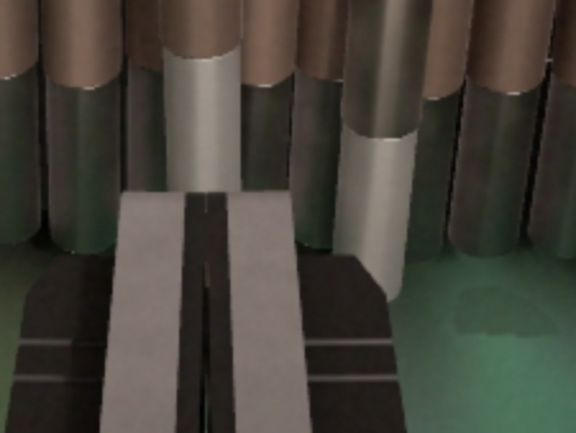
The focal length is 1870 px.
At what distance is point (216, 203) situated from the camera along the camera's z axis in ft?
0.478

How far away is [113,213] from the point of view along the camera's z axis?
0.312 metres

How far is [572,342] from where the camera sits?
31.7 cm

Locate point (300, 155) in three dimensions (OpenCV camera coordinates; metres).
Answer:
(0.002, -0.010, 0.304)

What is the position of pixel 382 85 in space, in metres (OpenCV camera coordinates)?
(0.014, -0.020, 0.283)

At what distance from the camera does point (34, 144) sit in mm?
304

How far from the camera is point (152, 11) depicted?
0.938 ft

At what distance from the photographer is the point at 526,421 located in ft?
0.994

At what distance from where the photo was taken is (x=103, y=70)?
0.293m

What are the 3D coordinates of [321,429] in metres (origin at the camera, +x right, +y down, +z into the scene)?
(0.002, 0.015, 0.131)

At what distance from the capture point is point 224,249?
141 millimetres

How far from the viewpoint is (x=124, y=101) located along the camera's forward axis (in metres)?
0.308
